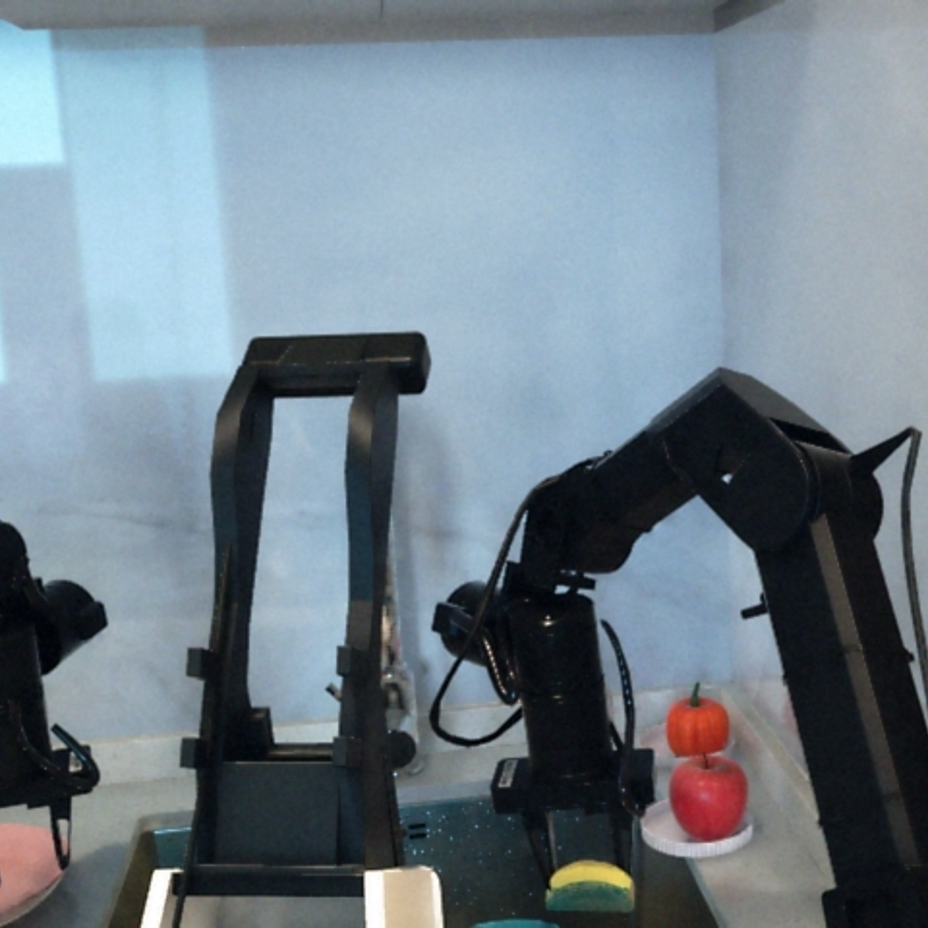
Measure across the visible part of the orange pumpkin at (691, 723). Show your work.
Actual span: about 6.8 cm
Edges: (671, 703), (720, 752)
Apparent span = sqrt((720 - 671)^2 + (752 - 703)^2) = 69 px
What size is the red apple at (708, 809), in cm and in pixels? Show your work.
Actual span: about 7.6 cm
Edges: (708, 754), (708, 841)
Apparent span = 841 - 754 = 87 px
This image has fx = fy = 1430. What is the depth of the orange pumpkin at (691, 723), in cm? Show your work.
Distance from the camera = focal length * actual span / apparent span = 1430 * 6.8 / 69 = 140.9 cm
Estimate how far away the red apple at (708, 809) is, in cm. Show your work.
Distance from the camera = focal length * actual span / apparent span = 1430 * 7.6 / 87 = 124.9 cm
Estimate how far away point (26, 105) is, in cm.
134.2
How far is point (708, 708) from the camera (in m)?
1.439
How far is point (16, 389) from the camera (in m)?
1.386
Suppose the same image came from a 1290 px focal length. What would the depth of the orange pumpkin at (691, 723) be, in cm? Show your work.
Distance from the camera = focal length * actual span / apparent span = 1290 * 6.8 / 69 = 127.1 cm
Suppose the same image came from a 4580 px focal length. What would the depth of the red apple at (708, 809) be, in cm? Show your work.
Distance from the camera = focal length * actual span / apparent span = 4580 * 7.6 / 87 = 400.1 cm
